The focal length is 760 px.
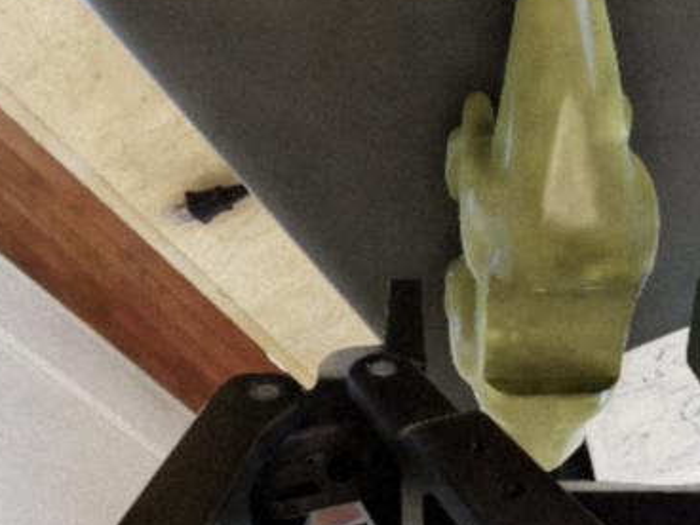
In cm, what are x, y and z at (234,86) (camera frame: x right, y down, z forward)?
(-2.9, -4.4, 19.4)

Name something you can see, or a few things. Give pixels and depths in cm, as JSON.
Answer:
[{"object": "green toy animal", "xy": [579, 255], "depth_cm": 15.2}, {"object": "power cord", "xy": [213, 206], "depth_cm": 44.1}]

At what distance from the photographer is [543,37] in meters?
0.151

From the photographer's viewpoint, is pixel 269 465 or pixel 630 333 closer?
pixel 269 465

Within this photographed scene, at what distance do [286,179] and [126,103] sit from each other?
250 mm

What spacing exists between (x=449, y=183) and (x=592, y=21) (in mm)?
62

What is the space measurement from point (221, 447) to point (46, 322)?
5.612 ft

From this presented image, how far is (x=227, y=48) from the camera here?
188mm

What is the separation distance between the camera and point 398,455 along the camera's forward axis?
104 mm

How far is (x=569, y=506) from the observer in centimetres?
8.2

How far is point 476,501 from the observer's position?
8.4cm

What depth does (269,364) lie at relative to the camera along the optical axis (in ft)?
5.954

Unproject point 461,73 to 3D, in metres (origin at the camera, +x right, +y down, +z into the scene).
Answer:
(0.027, -0.046, 0.189)

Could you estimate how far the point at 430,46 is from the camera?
18.5 cm

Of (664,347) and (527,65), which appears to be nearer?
(527,65)

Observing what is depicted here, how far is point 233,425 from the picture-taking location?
0.356 feet

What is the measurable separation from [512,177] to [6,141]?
59.85 inches

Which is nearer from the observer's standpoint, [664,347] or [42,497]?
[664,347]
